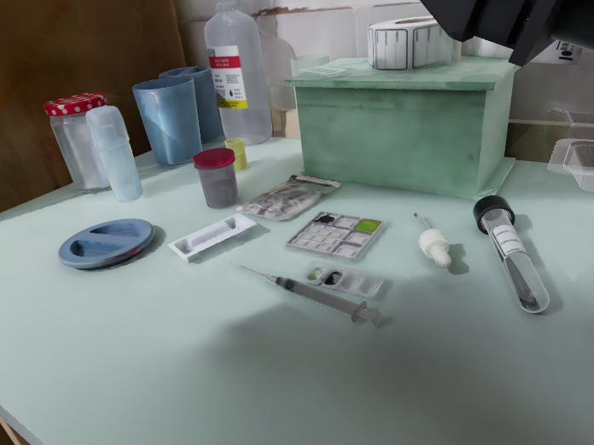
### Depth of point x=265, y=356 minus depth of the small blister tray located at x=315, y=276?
-0.067 m

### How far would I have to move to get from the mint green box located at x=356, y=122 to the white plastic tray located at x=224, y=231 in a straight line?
0.190 m

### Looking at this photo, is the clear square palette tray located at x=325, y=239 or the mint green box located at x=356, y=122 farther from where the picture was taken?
the mint green box

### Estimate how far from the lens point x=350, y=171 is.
0.523 m

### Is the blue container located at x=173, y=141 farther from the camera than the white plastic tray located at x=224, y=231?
yes

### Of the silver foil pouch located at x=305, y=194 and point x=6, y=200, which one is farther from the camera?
point x=6, y=200

